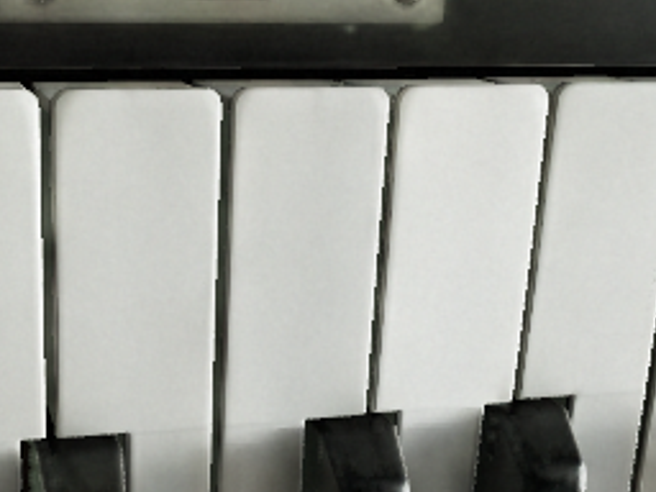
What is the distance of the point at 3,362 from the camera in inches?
6.18

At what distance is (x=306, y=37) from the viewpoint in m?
0.182

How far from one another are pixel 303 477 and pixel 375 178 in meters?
0.048

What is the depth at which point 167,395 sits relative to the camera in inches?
6.56

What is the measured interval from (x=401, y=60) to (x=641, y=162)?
3.9cm

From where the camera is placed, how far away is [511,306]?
0.182 m

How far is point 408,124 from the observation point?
0.169m

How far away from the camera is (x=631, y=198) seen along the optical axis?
184mm

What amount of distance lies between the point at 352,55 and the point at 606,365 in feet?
0.203

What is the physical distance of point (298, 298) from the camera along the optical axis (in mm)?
170

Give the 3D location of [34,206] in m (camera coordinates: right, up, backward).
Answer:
(-0.038, 0.005, -0.153)

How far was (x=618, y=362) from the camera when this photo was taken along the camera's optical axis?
0.191m

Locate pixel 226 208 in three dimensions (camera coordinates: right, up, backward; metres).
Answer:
(-0.014, 0.005, -0.164)

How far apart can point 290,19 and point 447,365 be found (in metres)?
0.056

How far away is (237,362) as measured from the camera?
6.65 inches

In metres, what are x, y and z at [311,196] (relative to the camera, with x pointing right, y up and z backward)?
(-0.002, 0.007, -0.167)
